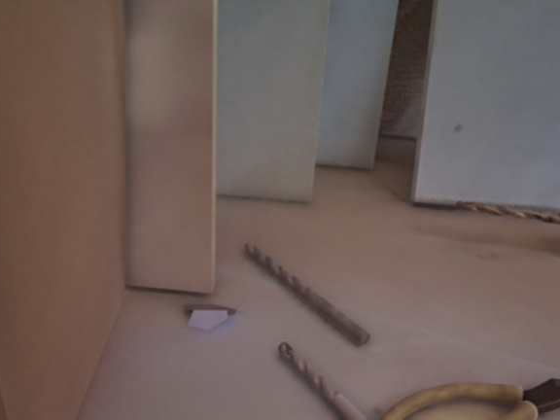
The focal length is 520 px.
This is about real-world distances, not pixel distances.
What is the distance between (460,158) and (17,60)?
50.7 centimetres

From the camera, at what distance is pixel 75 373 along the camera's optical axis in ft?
1.106

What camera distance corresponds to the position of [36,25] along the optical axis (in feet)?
0.815

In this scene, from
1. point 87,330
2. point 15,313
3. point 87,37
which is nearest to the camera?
point 15,313

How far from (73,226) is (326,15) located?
0.347 m

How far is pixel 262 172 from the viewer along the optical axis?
0.610m

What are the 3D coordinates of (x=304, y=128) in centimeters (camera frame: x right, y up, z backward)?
(2.8, 9.1, -58.5)

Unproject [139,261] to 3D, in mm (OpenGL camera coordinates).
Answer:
(-122, -44, -452)

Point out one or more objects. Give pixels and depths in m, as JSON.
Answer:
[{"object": "yellow handled pliers", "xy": [552, 388], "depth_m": 0.381}]

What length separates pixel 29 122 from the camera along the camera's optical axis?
24.8cm

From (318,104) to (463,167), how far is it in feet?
0.625

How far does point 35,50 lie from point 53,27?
0.086ft

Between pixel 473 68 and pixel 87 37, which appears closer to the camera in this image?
pixel 87 37

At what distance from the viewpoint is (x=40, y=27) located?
9.96 inches

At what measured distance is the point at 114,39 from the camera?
37.3cm

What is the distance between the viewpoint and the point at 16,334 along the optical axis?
24.9 cm

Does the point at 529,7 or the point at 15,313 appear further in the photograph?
the point at 529,7

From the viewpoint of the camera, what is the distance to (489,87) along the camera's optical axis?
0.604 metres
